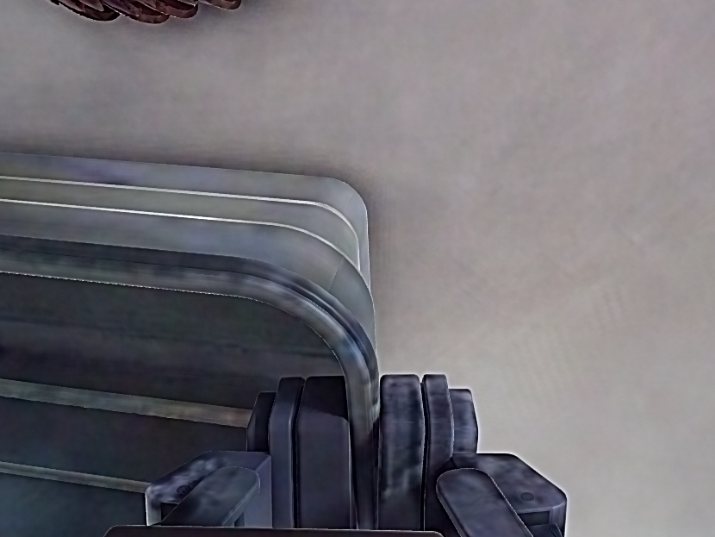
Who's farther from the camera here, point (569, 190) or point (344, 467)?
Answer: point (569, 190)
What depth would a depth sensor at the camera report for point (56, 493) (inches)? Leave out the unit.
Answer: 7.7
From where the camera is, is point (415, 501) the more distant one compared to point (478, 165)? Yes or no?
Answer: No
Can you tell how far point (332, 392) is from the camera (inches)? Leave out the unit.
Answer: 5.0
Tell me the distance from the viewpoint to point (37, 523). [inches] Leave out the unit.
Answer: 7.4
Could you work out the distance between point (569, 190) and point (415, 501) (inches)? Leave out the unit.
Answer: 3.7
